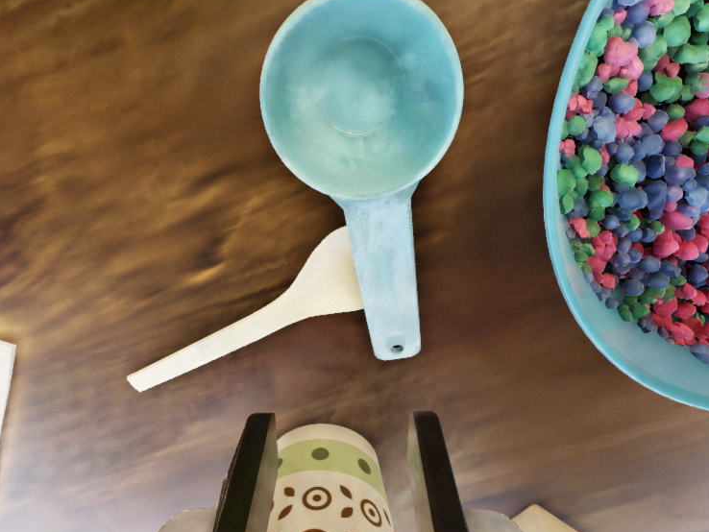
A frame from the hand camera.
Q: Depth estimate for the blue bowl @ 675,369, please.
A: Estimated at 14.4 centimeters.
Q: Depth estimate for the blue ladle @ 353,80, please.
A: Estimated at 15.7 centimeters.
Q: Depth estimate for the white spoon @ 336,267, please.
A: Estimated at 18.5 centimeters.
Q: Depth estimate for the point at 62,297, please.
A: Estimated at 19.2 centimeters.
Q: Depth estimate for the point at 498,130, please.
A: Estimated at 16.8 centimeters.
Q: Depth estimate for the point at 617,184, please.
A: Estimated at 13.7 centimeters.
